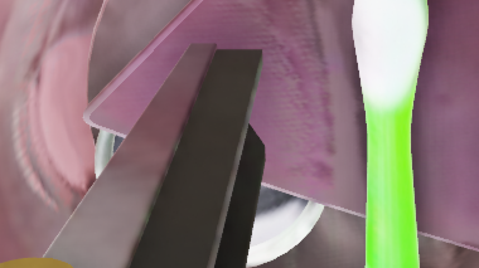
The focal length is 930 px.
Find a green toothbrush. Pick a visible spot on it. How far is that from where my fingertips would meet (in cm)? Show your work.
Where the fingertips would meet: pixel (374, 104), depth ≈ 15.5 cm
Green toothbrush: pixel (388, 235), depth ≈ 18.1 cm
Ahead = object depth - fingertip depth = 18.1 - 15.5 = 2.6 cm
Right of the fingertips ≈ 0.4 cm
Down from the fingertips ≈ 2.8 cm
Total distance = √(ahead² + right² + down²) = √(2.6² + 0.4² + 2.8²) = 3.8 cm
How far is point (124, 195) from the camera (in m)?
0.103
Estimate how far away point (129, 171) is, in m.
0.108
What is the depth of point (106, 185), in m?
0.105
